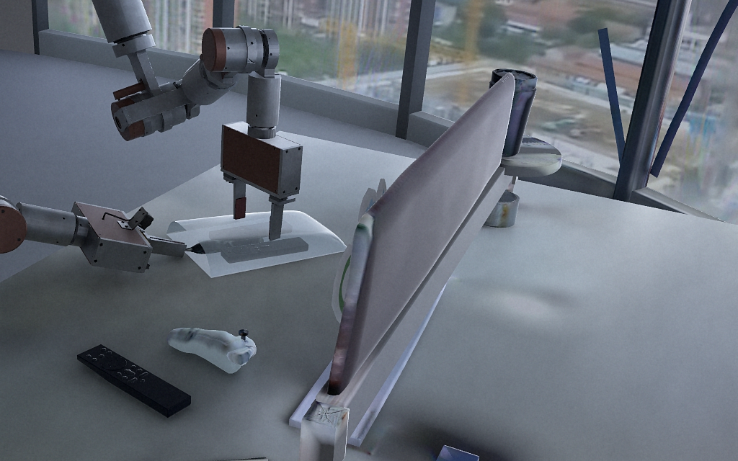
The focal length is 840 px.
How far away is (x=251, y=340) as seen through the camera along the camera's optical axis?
112.2 cm

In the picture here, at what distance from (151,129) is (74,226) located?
0.332 metres

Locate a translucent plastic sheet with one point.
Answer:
(233, 252)

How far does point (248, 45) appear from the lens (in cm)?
127.0

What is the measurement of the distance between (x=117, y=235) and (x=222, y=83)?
1.006 feet

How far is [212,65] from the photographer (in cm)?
126.9

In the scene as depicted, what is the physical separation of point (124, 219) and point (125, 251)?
9.3cm

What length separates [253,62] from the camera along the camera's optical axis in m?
1.285

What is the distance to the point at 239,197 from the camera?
1452mm

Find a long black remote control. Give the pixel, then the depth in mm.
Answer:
(119, 377), 1034 mm

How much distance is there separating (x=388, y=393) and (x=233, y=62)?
55.0 cm

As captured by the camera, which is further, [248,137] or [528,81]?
[528,81]

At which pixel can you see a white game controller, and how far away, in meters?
(242, 347), 1.083 meters

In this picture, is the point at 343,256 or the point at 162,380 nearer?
the point at 343,256

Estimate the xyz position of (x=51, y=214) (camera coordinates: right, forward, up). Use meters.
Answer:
(-0.466, 1.237, 0.024)

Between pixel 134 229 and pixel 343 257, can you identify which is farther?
pixel 134 229

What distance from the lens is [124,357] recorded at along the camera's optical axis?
1076 mm

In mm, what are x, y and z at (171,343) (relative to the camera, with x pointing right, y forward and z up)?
(-264, 1125, -151)

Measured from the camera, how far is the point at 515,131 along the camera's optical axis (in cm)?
154.1

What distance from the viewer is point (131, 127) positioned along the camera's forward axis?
1.503 metres
